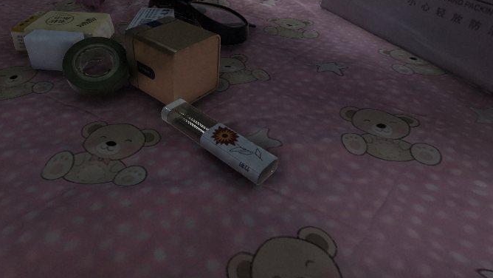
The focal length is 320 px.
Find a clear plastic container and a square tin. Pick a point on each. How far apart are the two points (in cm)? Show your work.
Clear plastic container: pixel (257, 170), depth ~ 16.7 cm
Square tin: pixel (182, 63), depth ~ 21.0 cm
Gap across the image ~ 7.5 cm
Depth gap = 21.0 - 16.7 = 4.3 cm
Straight-line distance = sqrt(gap across the image**2 + depth gap**2) = sqrt(7.5**2 + 4.3**2) = 8.6 cm
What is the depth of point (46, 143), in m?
0.199
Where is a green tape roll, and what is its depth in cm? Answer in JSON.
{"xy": [106, 50], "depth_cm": 24.6}
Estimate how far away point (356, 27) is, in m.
0.368
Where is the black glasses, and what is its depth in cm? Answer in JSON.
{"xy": [235, 32], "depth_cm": 31.2}
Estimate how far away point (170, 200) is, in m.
0.159
